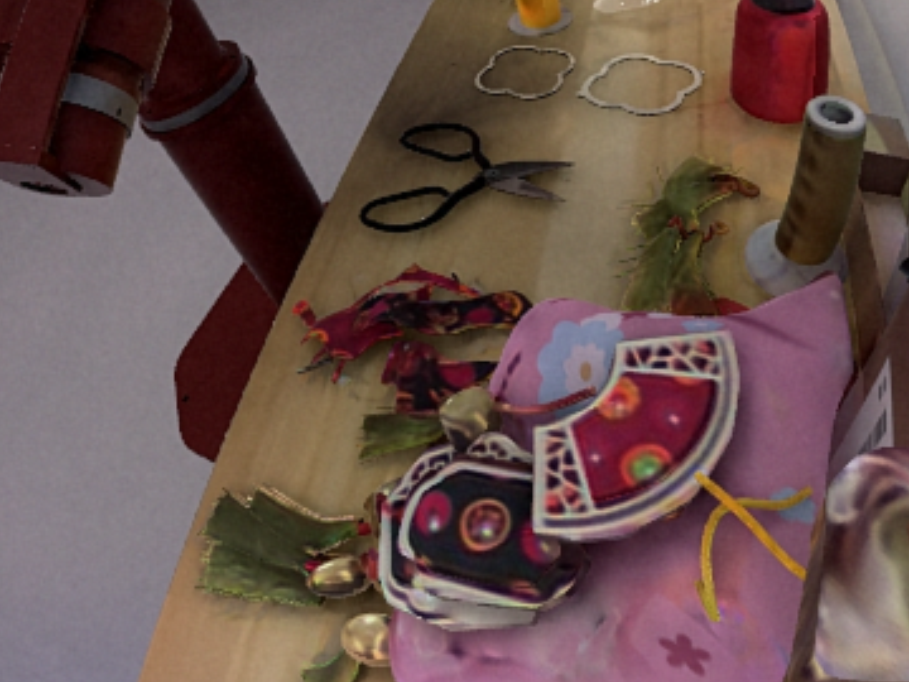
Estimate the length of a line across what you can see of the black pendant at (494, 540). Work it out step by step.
Physical size ≈ 6.0 cm
Edge pixels: (486, 606), (506, 459)
Size in pixels = √((506 - 486)² + (606 - 459)²) = 148 px
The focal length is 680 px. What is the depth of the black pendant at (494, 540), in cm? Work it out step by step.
Depth = focal length · physical size / size in pixels = 680 · 6.0 / 148 = 27.6 cm
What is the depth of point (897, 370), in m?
0.199
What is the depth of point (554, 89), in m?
0.476
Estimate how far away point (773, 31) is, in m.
0.345
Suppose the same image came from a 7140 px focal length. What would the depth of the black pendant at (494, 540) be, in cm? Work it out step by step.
Depth = focal length · physical size / size in pixels = 7140 · 6.0 / 148 = 289.5 cm
